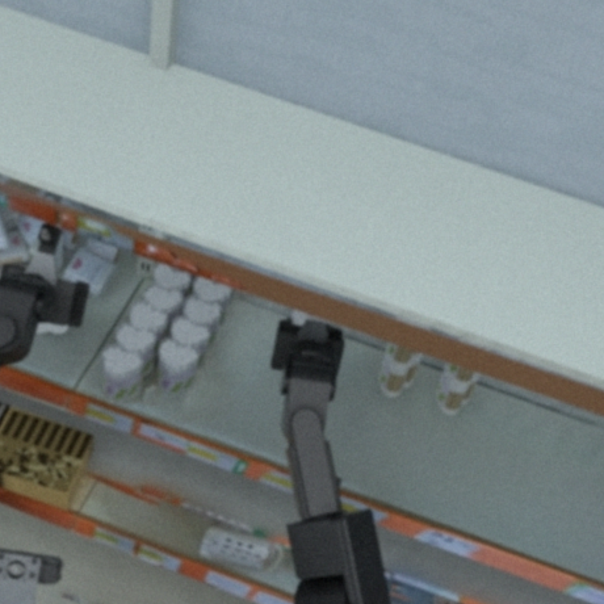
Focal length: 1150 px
The range from the camera to the point at (4, 473) is 202cm.
The range from the camera to the tan camouflage box at (19, 458) is 205cm.
The range from the camera to the point at (5, 353) is 152cm.
The range from the camera to the point at (126, 384) is 175cm.
The range from the camera to the point at (114, 389) is 175cm.
The range from the camera to the point at (301, 348) is 165cm.
In camera coordinates, the point at (303, 344) has a depth of 167cm.
